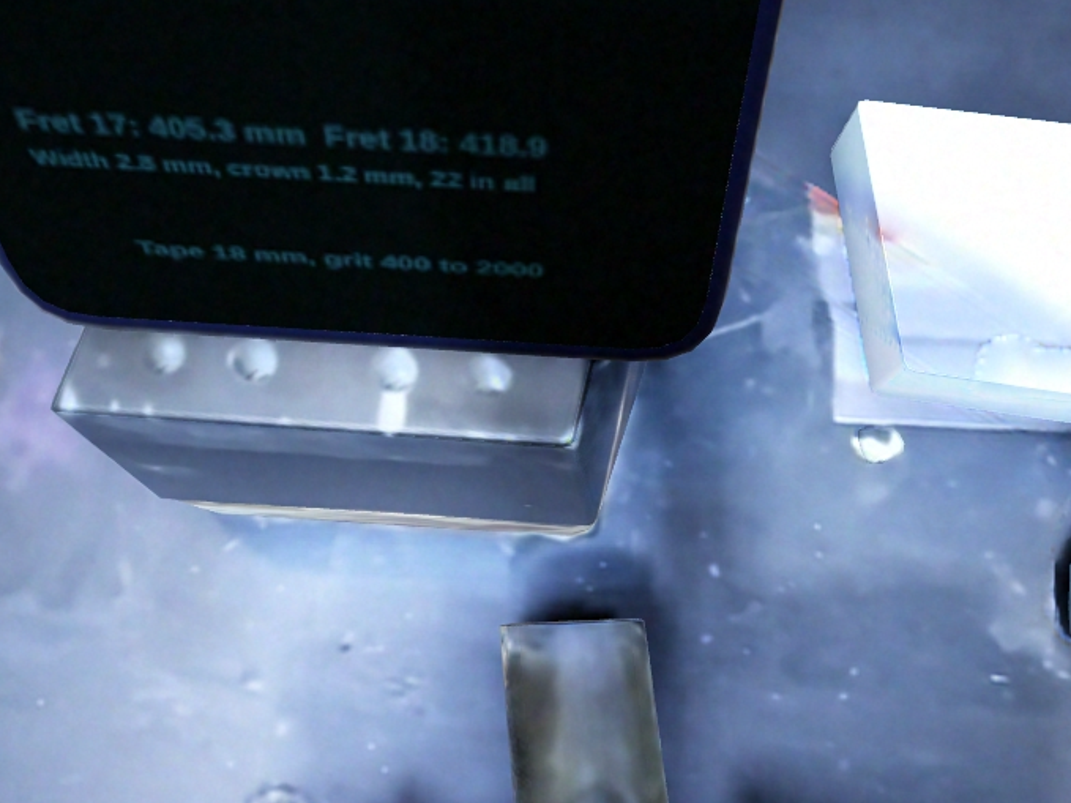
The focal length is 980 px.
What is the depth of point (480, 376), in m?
0.105
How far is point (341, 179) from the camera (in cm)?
8.9
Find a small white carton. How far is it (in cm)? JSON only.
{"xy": [934, 245], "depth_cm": 14.7}
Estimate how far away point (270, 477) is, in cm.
12.3
